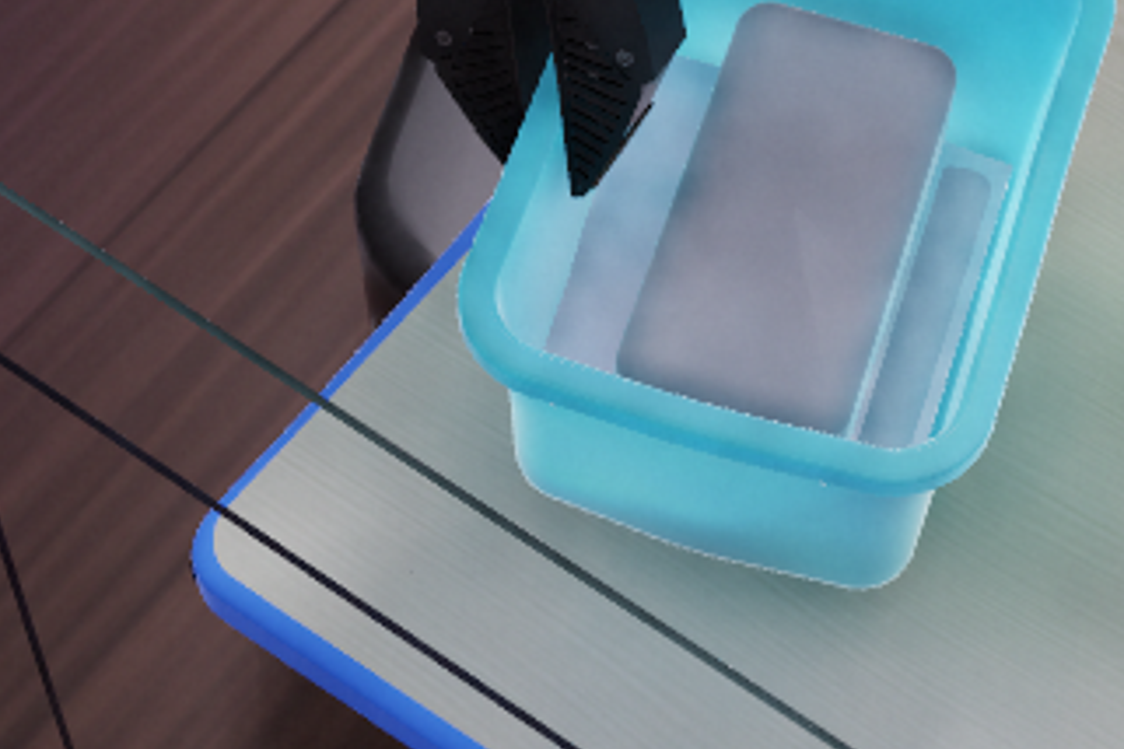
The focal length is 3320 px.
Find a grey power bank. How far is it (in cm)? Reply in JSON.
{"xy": [845, 176], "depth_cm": 96.6}
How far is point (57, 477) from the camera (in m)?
1.806
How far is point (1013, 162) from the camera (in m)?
1.035
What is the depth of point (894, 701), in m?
0.976
